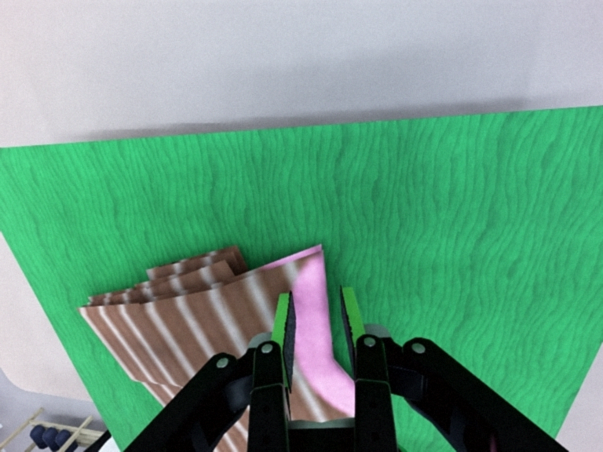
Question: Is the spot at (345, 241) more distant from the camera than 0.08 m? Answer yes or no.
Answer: Yes

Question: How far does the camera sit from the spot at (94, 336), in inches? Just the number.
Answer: 9.5

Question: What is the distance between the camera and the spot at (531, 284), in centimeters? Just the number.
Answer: 14.7

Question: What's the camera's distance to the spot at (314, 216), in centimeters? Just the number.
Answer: 15.6

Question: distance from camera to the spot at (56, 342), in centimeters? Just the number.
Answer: 43.3

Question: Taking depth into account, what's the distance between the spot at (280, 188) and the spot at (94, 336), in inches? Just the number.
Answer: 9.5

